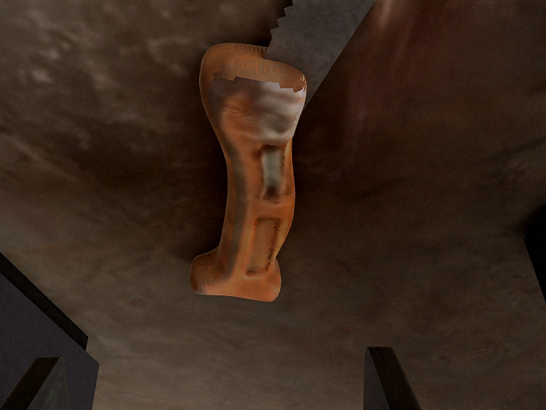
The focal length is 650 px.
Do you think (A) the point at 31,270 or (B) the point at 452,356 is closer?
(A) the point at 31,270

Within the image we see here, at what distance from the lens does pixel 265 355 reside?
0.44 metres

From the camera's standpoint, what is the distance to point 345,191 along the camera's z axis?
314 mm

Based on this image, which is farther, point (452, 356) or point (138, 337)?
point (452, 356)

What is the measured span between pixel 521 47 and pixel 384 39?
0.05m

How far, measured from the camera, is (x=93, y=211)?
12.63 inches

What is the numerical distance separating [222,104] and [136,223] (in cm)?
11.0

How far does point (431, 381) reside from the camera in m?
0.47

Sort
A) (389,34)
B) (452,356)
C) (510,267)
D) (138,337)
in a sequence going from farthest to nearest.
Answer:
(452,356) → (138,337) → (510,267) → (389,34)

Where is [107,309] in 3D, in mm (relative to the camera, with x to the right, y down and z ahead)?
(-99, 62, 388)

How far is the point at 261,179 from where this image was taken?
275 millimetres

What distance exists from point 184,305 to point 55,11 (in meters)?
0.20

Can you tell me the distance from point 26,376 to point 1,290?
206 mm

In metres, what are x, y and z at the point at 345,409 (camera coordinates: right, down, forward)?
(0.056, 0.159, 0.503)

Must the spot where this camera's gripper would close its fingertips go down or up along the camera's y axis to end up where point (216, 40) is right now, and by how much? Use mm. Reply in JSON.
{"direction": "up", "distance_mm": 105}

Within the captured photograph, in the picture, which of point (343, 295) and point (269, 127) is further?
point (343, 295)

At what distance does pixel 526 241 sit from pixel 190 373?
24.2 centimetres

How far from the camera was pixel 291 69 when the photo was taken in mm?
243

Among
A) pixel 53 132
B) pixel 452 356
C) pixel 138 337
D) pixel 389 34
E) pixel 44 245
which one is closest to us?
pixel 389 34

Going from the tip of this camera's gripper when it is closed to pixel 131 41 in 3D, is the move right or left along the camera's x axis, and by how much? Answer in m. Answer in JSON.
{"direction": "left", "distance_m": 0.040}

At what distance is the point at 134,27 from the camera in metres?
0.24

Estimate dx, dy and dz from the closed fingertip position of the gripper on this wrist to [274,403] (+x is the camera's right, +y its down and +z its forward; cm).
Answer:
(1.4, 10.9, 32.9)

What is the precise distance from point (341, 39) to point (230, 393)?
31.8 cm

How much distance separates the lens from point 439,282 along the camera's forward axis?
375 mm

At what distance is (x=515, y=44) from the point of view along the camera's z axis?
0.25 meters

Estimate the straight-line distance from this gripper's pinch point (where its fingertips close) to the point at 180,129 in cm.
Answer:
14.3

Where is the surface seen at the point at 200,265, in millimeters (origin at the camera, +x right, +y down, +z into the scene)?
(-38, 32, 341)
